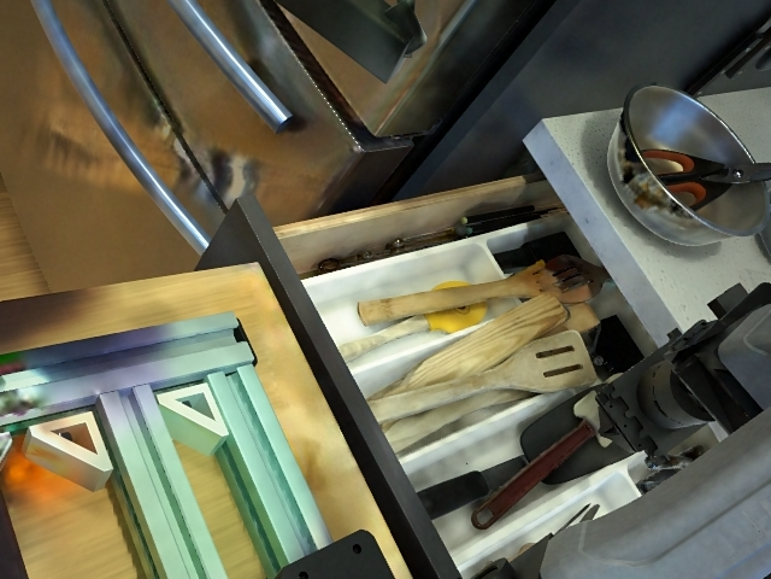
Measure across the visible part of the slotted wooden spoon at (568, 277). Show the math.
Real size ≈ 6.5 cm
Edges: (547, 263), (596, 295)
Apparent size = √((596 - 547)² + (295 - 263)²) = 59 px
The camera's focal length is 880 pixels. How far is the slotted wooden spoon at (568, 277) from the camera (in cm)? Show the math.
Depth = focal length × real size / apparent size = 880 × 6.5 / 59 = 96.9 cm
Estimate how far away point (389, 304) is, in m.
0.891
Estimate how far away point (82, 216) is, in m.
1.330
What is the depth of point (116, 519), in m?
0.526
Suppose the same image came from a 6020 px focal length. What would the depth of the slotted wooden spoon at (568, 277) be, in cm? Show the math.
Depth = focal length × real size / apparent size = 6020 × 6.5 / 59 = 663.2 cm
